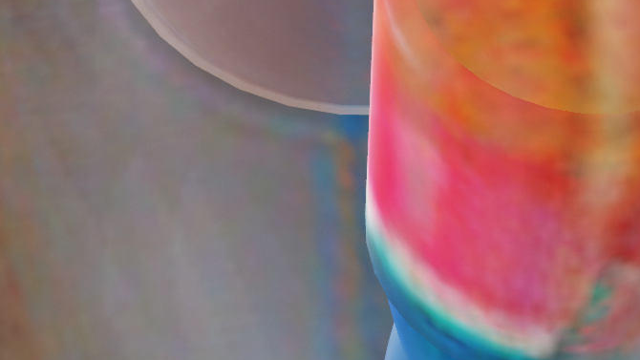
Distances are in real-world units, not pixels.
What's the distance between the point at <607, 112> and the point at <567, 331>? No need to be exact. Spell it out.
Three centimetres
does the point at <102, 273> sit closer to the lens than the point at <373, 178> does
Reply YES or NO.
NO
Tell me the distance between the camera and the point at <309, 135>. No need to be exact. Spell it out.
Thirty-five centimetres
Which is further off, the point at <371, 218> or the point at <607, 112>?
The point at <371, 218>
